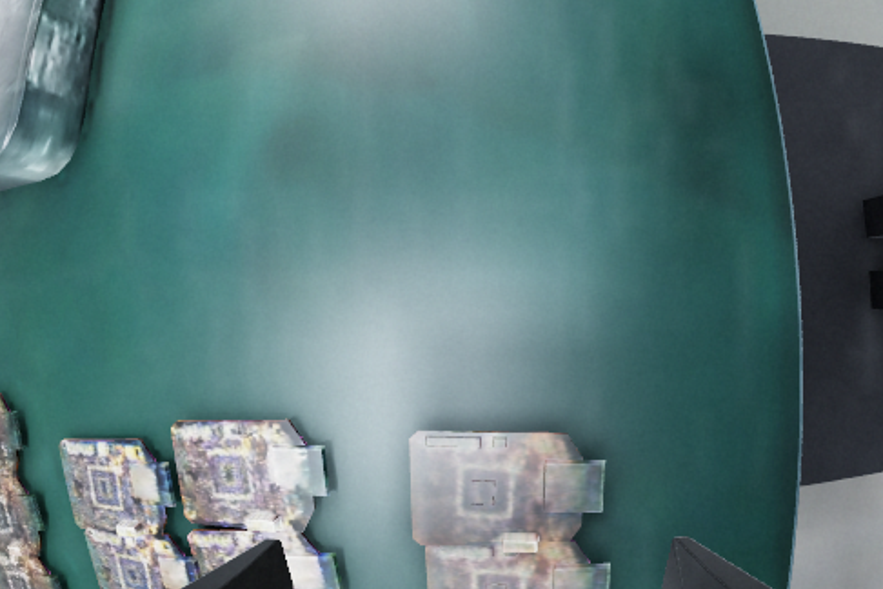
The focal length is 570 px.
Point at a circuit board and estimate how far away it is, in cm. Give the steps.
Location: (449, 482)
Opposite edges: (410, 491), (602, 491)
Apparent size = 602 - 410 = 192 px
True size ≈ 6.2 cm
Distance from the camera = focal length × true size / apparent size = 570 × 6.2 / 192 = 18.4 cm
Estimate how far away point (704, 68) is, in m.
0.160
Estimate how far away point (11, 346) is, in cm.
19.5
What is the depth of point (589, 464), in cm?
17.3
